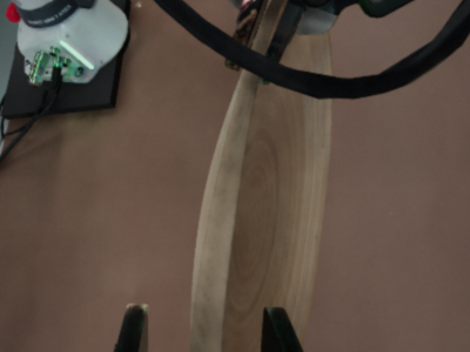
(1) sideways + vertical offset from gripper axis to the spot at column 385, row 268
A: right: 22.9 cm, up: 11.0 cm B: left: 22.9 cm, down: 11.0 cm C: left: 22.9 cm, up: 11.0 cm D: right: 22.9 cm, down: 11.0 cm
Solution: D: right: 22.9 cm, down: 11.0 cm
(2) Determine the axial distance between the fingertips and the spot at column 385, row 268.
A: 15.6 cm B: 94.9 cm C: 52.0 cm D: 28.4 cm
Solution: D: 28.4 cm
